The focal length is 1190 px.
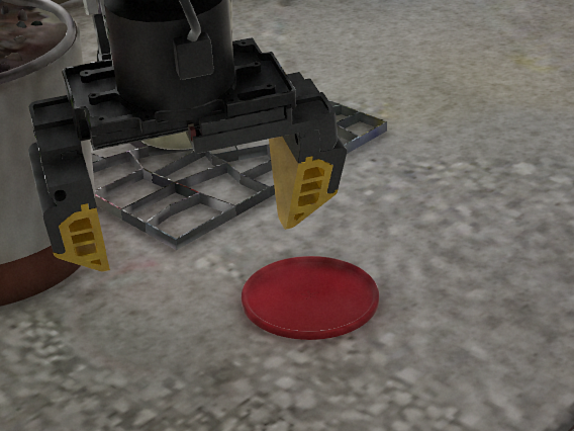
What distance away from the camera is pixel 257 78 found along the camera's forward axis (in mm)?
572

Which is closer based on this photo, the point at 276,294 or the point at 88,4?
the point at 88,4

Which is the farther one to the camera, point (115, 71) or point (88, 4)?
point (88, 4)

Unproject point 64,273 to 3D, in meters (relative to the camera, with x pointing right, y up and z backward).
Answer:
(-0.146, -0.038, -0.772)

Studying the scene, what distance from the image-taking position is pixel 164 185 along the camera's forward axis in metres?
0.878

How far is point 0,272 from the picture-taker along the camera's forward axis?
738 millimetres

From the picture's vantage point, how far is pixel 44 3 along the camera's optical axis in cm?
78.7

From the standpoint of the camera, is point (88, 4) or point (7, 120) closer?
point (88, 4)

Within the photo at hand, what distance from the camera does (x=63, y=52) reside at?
0.721 meters

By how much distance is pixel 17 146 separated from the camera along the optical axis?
70.4cm

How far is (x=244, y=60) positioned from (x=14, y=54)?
19.3cm

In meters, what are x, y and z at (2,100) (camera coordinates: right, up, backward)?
(-0.165, 0.067, -0.685)

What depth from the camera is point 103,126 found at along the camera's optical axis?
539mm

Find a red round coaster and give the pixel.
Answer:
(283, 286)

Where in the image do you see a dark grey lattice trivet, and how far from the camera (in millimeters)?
(233, 211), 837 millimeters

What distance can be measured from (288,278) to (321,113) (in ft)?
0.702

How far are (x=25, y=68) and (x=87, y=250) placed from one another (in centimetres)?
15.3

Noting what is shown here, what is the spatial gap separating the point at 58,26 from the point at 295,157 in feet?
0.835

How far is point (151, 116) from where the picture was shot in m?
0.541
